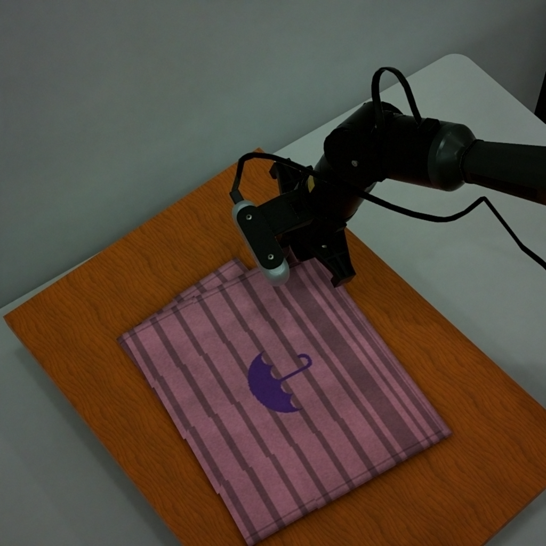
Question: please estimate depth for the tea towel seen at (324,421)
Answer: 0.970 m

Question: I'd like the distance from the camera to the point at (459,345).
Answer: 1.026 m

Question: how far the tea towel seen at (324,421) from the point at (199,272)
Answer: 0.229 m

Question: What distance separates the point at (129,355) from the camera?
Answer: 1.031 m

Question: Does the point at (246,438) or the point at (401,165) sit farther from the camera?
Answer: The point at (246,438)

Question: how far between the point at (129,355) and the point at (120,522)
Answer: 0.177 m

